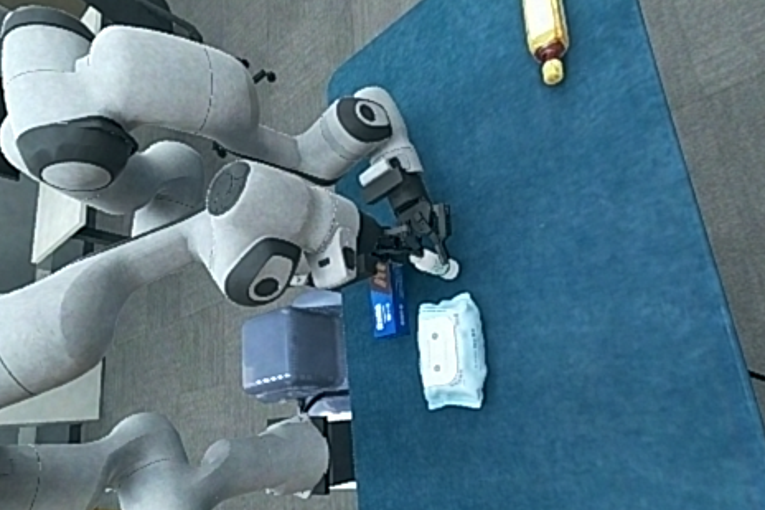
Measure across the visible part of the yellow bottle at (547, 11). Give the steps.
Actual size ≈ 6.5 cm
Edges: (524, 16), (563, 9)
Apparent size = √((563 − 524)² + (16 − 9)²) = 40 px
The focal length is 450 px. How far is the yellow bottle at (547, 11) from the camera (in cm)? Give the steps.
Distance from the camera = focal length × actual size ÷ apparent size = 450 × 6.5 ÷ 40 = 73.1 cm
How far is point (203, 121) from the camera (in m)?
0.570
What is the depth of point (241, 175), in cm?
49.5
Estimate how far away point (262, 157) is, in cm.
72.5
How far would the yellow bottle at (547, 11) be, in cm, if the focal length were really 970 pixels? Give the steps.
Distance from the camera = focal length × actual size ÷ apparent size = 970 × 6.5 ÷ 40 = 157.6 cm
